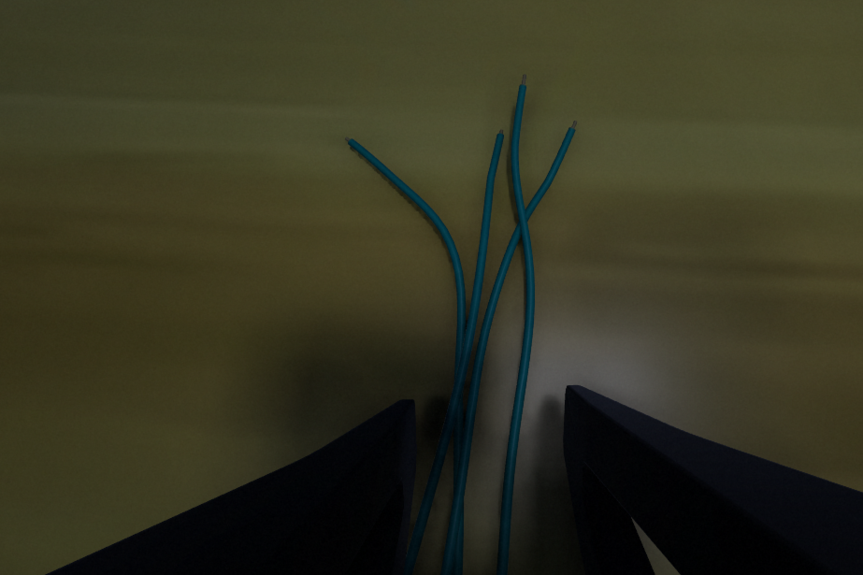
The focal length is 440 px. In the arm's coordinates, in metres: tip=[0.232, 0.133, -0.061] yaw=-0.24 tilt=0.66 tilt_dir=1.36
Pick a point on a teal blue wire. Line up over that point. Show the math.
Teal blue wire: pixel (454, 399)
Going straight down, the gripper lands at: (490, 424)
Offset right in the image ≈ -0.007 m
Offset up in the image ≈ 0.004 m
Image right, in the arm's axes = (cos(yaw), sin(yaw)) = (cos(-0.24), sin(-0.24)) = (0.971, -0.238)
Image up, in the arm's axes = (-sin(yaw), cos(yaw)) = (0.238, 0.971)
Move = offset right * image right + offset up * image up = -0.007 * (0.971, -0.238) + 0.004 * (0.238, 0.971) = (-0.006, 0.006) m
Goal = tip + move = (0.232, 0.133) + (-0.006, 0.006) = (0.226, 0.139) m
Length of the move = sqrt((-0.006)^2 + 0.006^2) = 0.008 m
Lined up before the move (within 0.02 m)? 0.008 < 0.02, so yes
